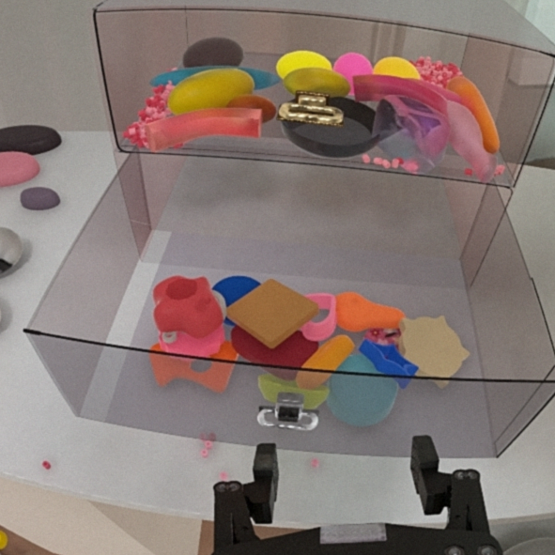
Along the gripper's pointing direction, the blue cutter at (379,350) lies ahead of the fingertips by 162mm.
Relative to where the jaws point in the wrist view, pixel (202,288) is 15mm up.
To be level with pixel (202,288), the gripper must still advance 183mm.
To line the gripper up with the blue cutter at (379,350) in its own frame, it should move 36mm right and 27mm down.
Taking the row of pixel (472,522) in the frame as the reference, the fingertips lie above it.
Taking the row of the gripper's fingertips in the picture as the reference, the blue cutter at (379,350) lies above it.
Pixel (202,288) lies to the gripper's left.
